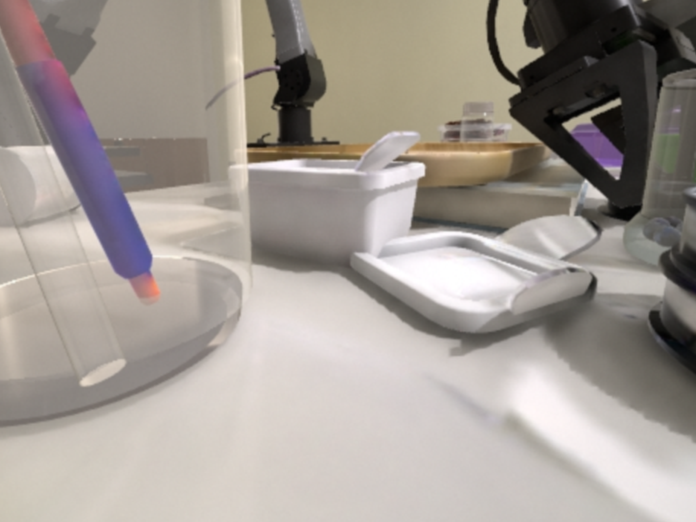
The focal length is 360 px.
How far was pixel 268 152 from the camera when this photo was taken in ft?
0.754

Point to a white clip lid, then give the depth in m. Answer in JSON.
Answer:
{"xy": [526, 262], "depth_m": 0.139}

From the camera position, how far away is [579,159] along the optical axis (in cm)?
21.3

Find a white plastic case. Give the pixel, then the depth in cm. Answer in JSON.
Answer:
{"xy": [357, 210], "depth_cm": 13.1}

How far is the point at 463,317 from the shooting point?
0.320 feet

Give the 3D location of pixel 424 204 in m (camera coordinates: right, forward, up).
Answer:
(0.045, 0.219, 0.038)

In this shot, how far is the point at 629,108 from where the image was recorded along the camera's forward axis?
0.606ft

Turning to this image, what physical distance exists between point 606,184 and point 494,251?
0.366ft

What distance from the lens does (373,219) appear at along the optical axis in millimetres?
133

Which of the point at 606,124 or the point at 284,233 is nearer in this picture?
the point at 284,233

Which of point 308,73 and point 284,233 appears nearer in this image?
point 284,233

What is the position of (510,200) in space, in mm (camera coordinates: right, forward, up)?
(84, 192, 35)

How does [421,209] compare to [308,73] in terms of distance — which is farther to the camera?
[308,73]

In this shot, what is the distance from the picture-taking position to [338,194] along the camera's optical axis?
13.2 cm

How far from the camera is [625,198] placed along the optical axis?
0.206m

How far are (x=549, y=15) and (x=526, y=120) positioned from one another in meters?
0.082

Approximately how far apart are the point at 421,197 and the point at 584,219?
97 millimetres

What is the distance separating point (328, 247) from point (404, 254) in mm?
33

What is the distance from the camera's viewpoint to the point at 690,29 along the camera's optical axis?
1.359m
